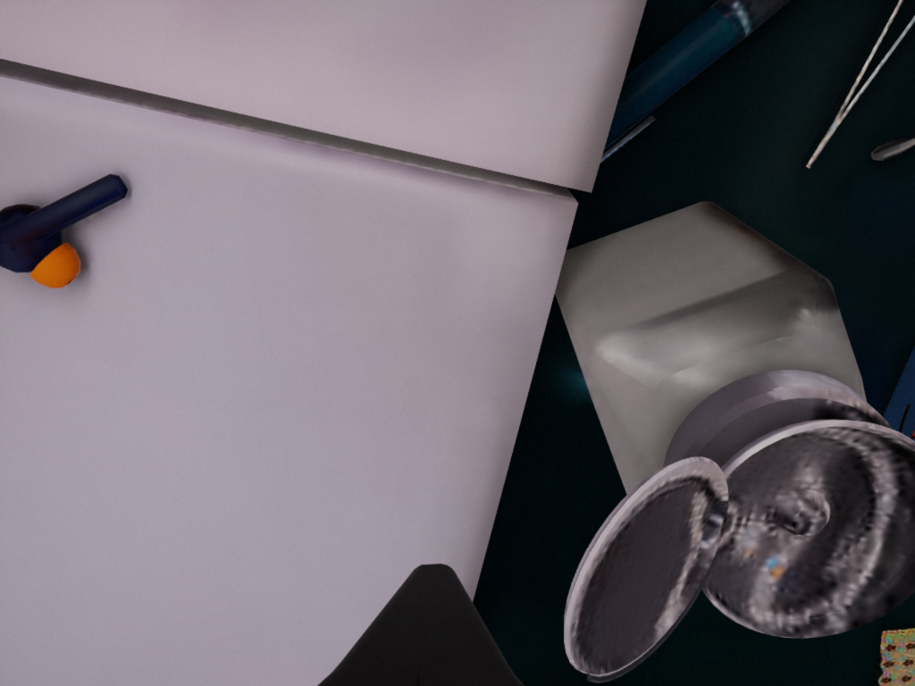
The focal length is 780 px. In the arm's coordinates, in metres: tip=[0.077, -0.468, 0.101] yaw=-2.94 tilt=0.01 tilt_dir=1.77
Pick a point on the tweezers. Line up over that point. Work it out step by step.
Tweezers: pixel (847, 96)
Spot straight below the gripper: (446, 324)
Error right in the picture ≈ 0.116 m
Error up in the picture ≈ 0.052 m
Picture right, in the arm's axes = (cos(yaw), sin(yaw)) = (cos(-2.94), sin(-2.94)) = (-0.980, -0.200)
Picture up, in the arm's axes = (-sin(yaw), cos(yaw)) = (0.200, -0.980)
Move = error right × picture right + error up × picture up = 0.116 × (-0.980, -0.200) + 0.052 × (0.200, -0.980) = (-0.103, -0.074) m
Goal = tip + move = (0.077, -0.468) + (-0.103, -0.074) = (-0.026, -0.542) m
Distance to move = √((-0.103)² + (-0.074)²) = 0.127 m
Lined up already (within 0.02 m)? 0.127 ≥ 0.02, so no
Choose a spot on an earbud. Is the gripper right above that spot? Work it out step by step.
Earbud: pixel (40, 233)
Spot straight below the gripper: (446, 324)
Error right in the picture ≈ -0.092 m
Error up in the picture ≈ 0.026 m
Picture right, in the arm's axes = (cos(yaw), sin(yaw)) = (cos(-2.94), sin(-2.94)) = (-0.980, -0.200)
Picture up, in the arm's axes = (-sin(yaw), cos(yaw)) = (0.200, -0.980)
Move = error right × picture right + error up × picture up = -0.092 × (-0.980, -0.200) + 0.026 × (0.200, -0.980) = (0.095, -0.007) m
Goal = tip + move = (0.077, -0.468) + (0.095, -0.007) = (0.172, -0.475) m
Distance to move = √(0.095² + (-0.007)²) = 0.095 m
Lined up (within 0.02 m)? 0.095 ≥ 0.02, so no
